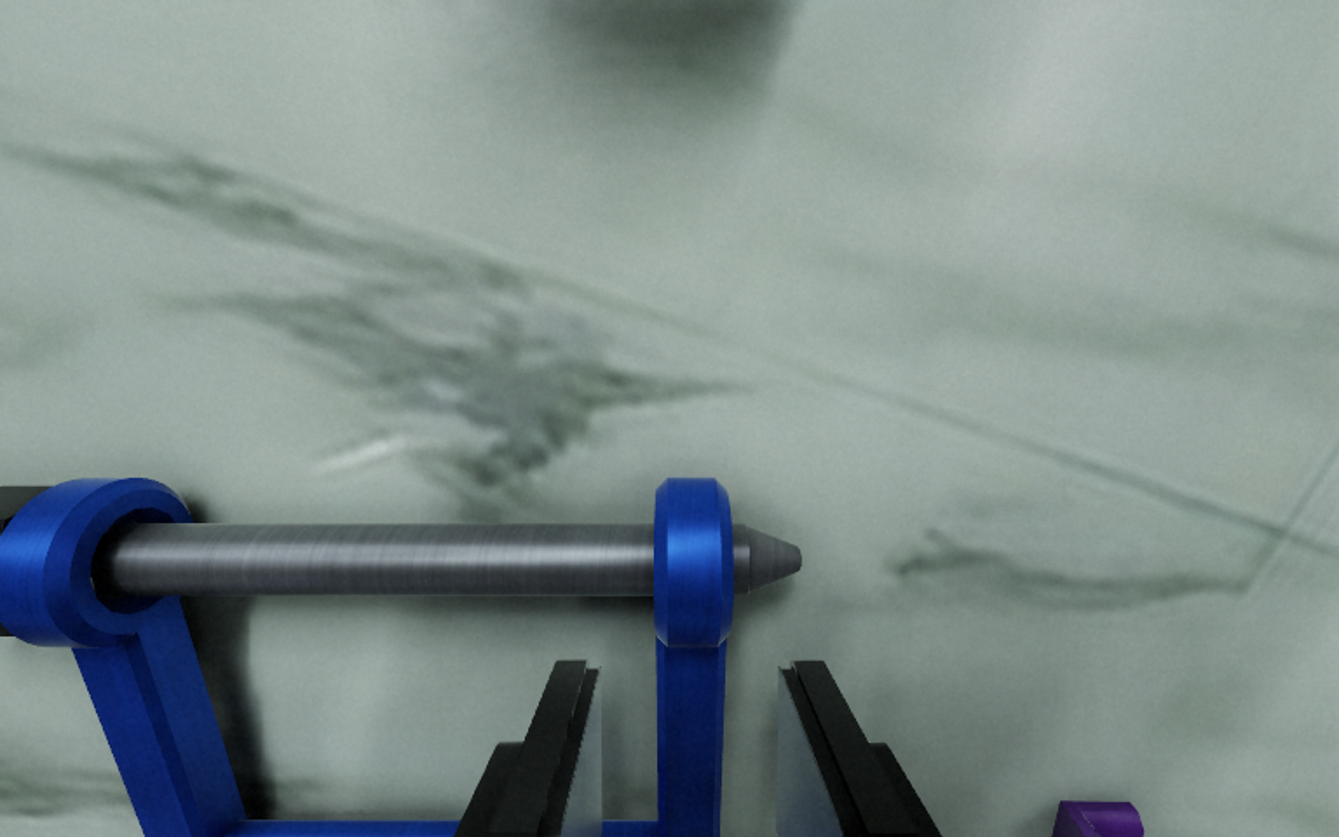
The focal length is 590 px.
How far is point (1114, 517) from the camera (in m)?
0.114
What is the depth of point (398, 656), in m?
0.123
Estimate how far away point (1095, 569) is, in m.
0.117
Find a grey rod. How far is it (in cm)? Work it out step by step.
Position in the image: (576, 557)
Edges: (372, 523), (372, 596)
Size in pixels = 596 - 523 = 73 px
Real size ~ 1.2 cm
Distance = focal length * real size / size in pixels = 590 * 1.2 / 73 = 9.7 cm
